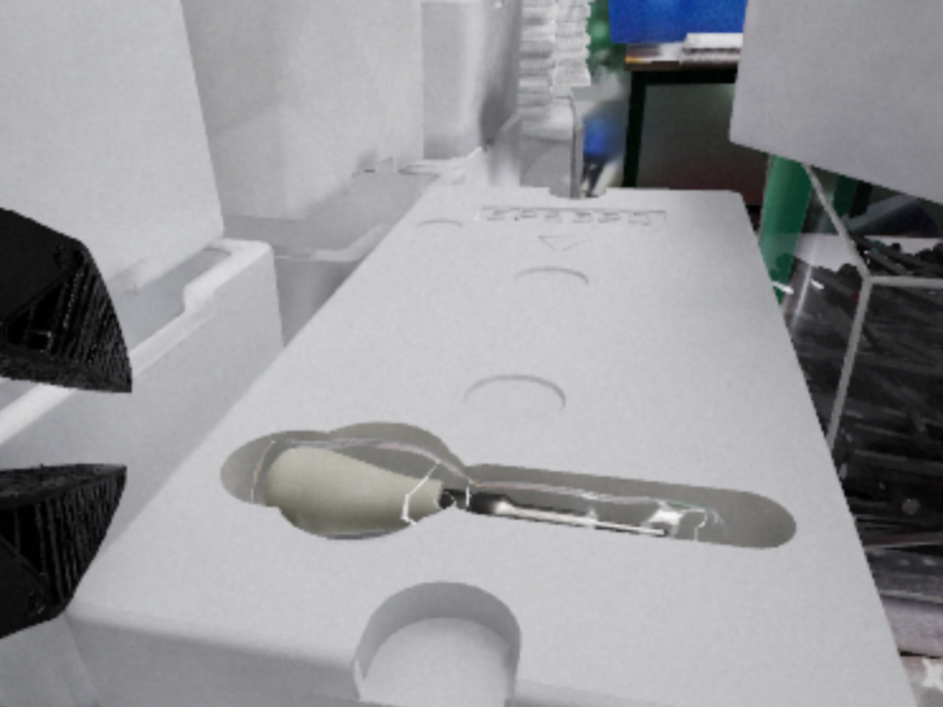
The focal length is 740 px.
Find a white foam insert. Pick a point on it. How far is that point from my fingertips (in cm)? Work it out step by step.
Where the fingertips would meet: pixel (110, 428), depth ≈ 19.5 cm
White foam insert: pixel (526, 477), depth ≈ 18.9 cm
Forward = object depth - fingertip depth = 18.9 - 19.5 = -0.6 cm
Right of the fingertips ≈ 10.8 cm
Down from the fingertips ≈ 1.2 cm
Distance = √(forward² + right² + down²) = √((-0.6)² + 10.8² + 1.2²) = 10.9 cm
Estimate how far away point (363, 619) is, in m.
0.147
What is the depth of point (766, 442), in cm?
19.2
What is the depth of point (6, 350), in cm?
12.8
